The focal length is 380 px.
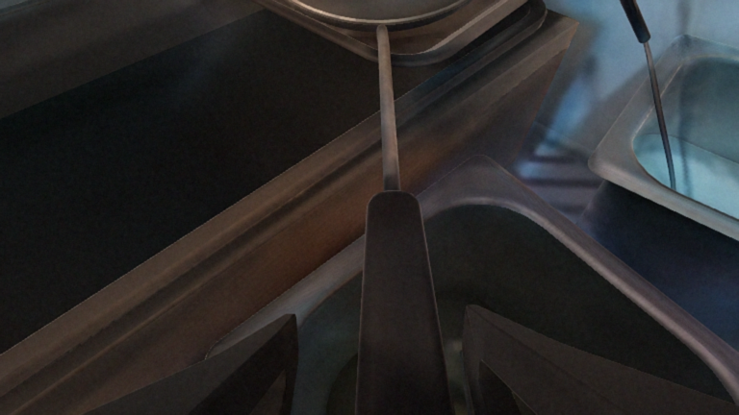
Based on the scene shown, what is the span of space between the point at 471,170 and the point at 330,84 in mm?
185

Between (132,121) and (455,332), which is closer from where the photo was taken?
(455,332)

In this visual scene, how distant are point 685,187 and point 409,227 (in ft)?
0.902

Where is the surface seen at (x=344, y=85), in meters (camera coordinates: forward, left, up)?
(0.332, 0.022, 0.106)

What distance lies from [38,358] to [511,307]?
9.03 inches

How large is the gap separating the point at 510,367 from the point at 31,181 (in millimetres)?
343

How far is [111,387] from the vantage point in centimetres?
15.8

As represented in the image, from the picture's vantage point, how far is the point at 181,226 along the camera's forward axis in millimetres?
252

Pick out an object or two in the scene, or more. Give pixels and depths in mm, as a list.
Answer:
- black handled ladle (633, 15): 199 mm

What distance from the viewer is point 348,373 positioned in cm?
23.3

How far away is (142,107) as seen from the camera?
32.0 centimetres

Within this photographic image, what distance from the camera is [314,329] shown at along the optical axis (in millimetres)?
169

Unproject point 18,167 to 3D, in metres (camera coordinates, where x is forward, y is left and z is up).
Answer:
(0.283, 0.260, 0.030)

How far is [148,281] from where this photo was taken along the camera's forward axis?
152 millimetres

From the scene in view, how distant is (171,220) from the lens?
25.5cm

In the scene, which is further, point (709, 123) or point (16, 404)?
point (709, 123)

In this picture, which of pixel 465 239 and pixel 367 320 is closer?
pixel 367 320

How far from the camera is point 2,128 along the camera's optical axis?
30.7cm
